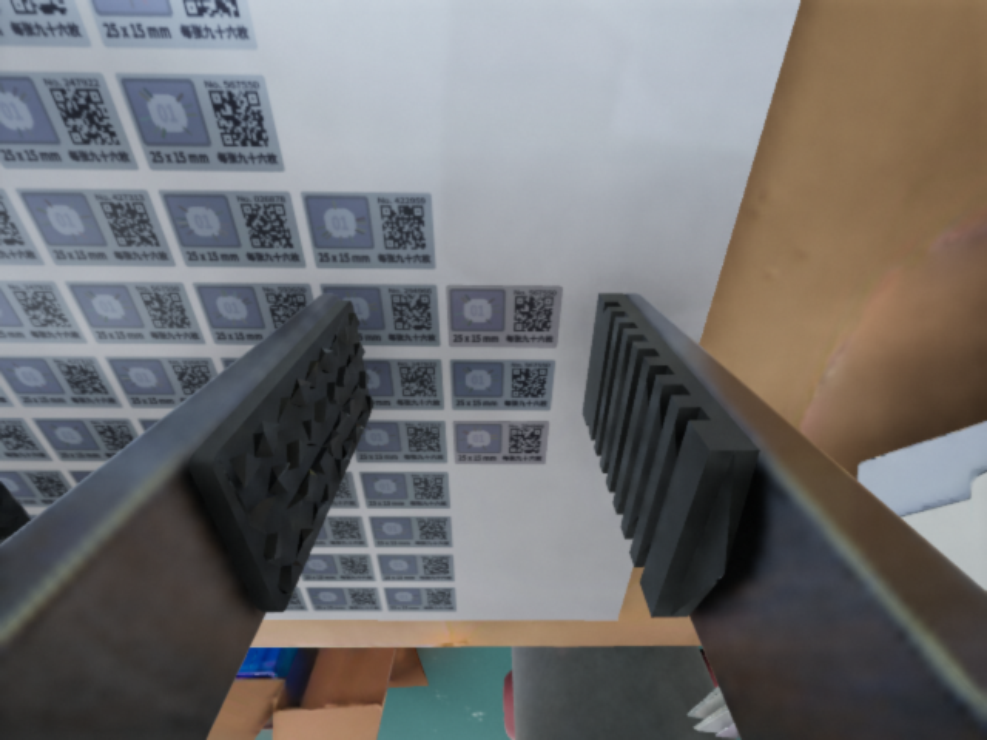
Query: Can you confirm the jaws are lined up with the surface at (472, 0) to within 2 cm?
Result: No.
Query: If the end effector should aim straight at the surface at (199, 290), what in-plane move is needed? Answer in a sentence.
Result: Aiming the tool tip at the surface at (199, 290) without moving forward requires 6.1 cm left and 0.5 cm up.
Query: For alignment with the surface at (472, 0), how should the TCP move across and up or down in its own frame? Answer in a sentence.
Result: The sideways and vertical offset from the gripper's axis to the surface at (472, 0) is 0.1 cm left and 5.3 cm up.
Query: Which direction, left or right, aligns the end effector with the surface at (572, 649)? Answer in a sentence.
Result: To bring the tool in line with the surface at (572, 649), nudge it right.
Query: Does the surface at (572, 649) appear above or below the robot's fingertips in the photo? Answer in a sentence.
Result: In the photo, the surface at (572, 649) is below the robot's fingertips.
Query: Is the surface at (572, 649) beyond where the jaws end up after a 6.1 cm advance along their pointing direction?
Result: Yes.
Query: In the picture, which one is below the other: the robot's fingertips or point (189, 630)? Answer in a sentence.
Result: In the picture, point (189, 630) is below the robot's fingertips.
